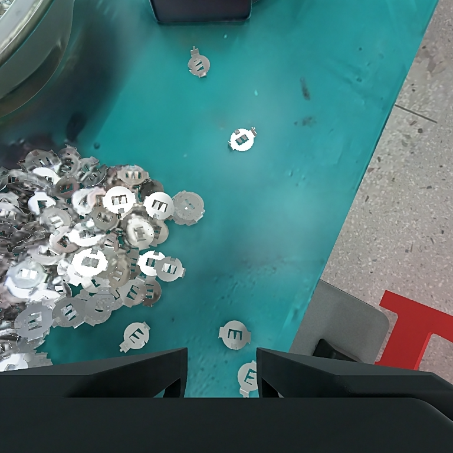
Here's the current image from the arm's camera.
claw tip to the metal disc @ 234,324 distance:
4.7 centimeters
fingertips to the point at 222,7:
24.0 centimeters
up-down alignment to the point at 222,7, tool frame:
up: 23.7 centimeters
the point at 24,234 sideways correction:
left: 13.4 centimeters
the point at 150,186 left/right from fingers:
left: 5.3 centimeters
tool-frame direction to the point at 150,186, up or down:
up
